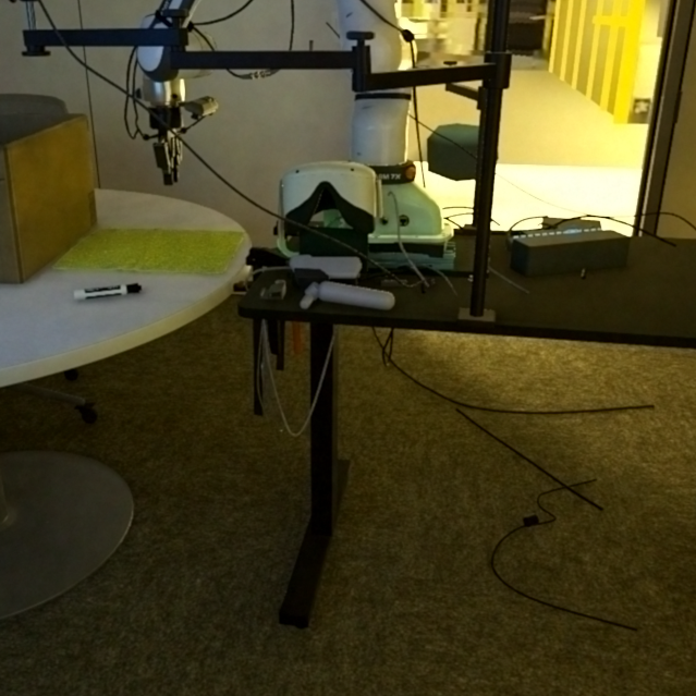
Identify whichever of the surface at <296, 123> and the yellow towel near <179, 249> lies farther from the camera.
the surface at <296, 123>

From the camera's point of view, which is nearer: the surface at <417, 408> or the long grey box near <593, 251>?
the long grey box near <593, 251>

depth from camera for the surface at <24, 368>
1.14 m

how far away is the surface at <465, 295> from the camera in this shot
1.38 m

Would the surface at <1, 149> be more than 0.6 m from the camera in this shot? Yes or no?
yes

